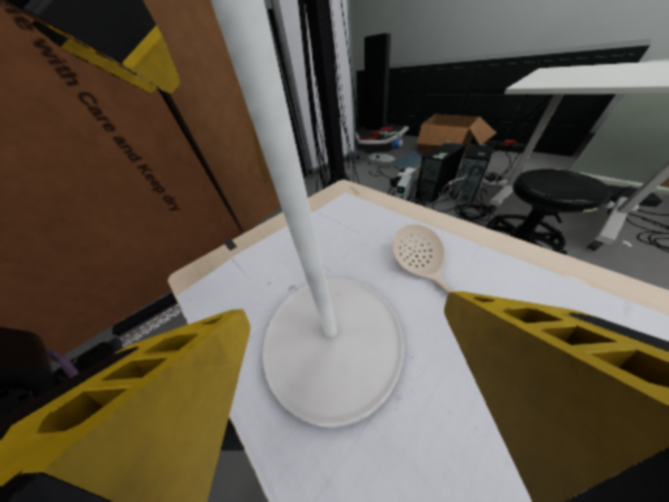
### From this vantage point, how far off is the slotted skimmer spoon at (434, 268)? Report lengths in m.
about 0.374m

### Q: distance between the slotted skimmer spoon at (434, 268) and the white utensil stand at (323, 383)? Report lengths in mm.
about 274mm

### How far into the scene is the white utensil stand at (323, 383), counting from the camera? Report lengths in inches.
about 10.0in

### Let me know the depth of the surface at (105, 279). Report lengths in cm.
about 107.4cm

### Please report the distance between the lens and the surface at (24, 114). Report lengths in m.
about 0.714m

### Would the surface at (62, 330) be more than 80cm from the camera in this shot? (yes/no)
yes

